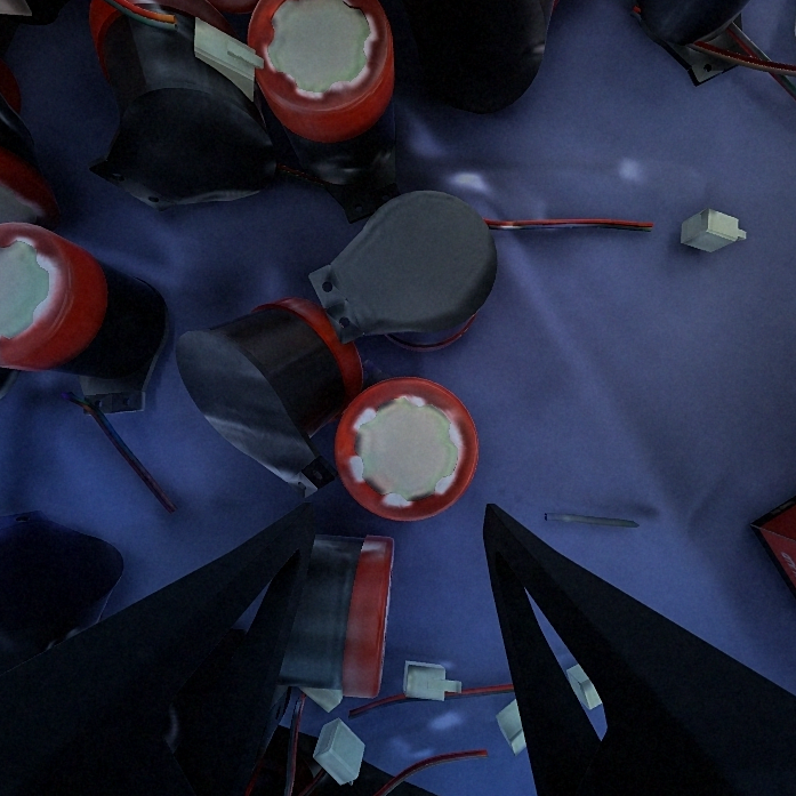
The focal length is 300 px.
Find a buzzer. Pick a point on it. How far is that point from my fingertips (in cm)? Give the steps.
Where the fingertips would meet: pixel (399, 518), depth ~ 10.5 cm
Buzzer: pixel (428, 458), depth ~ 10.6 cm
Ahead = object depth - fingertip depth = 10.6 - 10.5 = 0.1 cm
Right of the fingertips ~ 1.0 cm
Down from the fingertips ~ -2.0 cm
Straight-line distance = sqrt(ahead**2 + right**2 + down**2) = sqrt(0.1**2 + 1.0**2 + (-2.0)**2) = 2.2 cm
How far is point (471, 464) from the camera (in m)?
0.11
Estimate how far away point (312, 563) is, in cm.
10.9
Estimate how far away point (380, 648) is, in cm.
9.6
